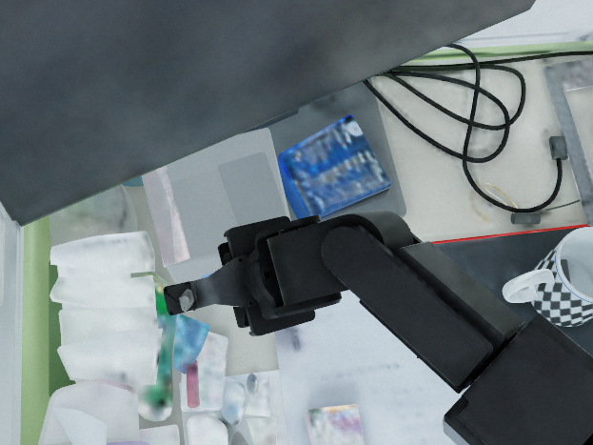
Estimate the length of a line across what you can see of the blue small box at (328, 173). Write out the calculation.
Real size ~ 9.3 cm
Opposite edges: (308, 137), (350, 210)
Size in pixels = sqrt((350 - 308)**2 + (210 - 137)**2) = 84 px
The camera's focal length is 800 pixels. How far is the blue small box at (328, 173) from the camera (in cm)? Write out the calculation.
Distance from the camera = focal length * real size / size in pixels = 800 * 9.3 / 84 = 88.6 cm
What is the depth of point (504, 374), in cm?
55.0
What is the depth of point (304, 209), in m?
0.866
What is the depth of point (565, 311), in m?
0.815
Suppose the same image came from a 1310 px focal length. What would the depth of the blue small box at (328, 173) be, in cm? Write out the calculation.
Distance from the camera = focal length * real size / size in pixels = 1310 * 9.3 / 84 = 145.0 cm
